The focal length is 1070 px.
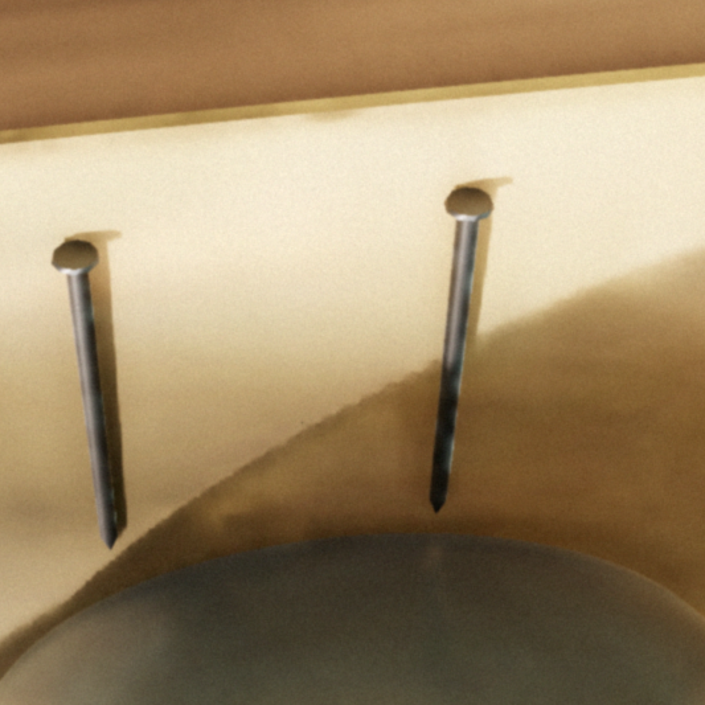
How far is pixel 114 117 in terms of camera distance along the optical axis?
0.152 meters

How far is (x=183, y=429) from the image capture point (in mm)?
178

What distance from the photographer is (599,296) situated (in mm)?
166

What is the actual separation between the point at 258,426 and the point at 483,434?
0.128 feet

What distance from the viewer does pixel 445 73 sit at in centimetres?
15.6

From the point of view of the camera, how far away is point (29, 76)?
15.8cm

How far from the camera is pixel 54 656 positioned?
7.68 inches

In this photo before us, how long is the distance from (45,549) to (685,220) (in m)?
0.126

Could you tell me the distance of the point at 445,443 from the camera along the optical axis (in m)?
0.183

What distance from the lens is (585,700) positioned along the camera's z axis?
0.160 meters

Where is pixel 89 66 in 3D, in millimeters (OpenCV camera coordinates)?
(-40, -44, 159)

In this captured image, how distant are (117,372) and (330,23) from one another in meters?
0.064

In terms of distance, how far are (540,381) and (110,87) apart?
3.28 inches

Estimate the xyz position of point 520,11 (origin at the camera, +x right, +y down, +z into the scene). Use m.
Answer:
(0.025, -0.052, 0.163)

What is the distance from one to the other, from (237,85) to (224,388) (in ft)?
0.158

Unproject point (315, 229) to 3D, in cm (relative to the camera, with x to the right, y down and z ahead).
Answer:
(-0.5, -1.7, 15.0)

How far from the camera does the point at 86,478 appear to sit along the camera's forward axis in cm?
18.5

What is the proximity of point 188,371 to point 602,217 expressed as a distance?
0.066m
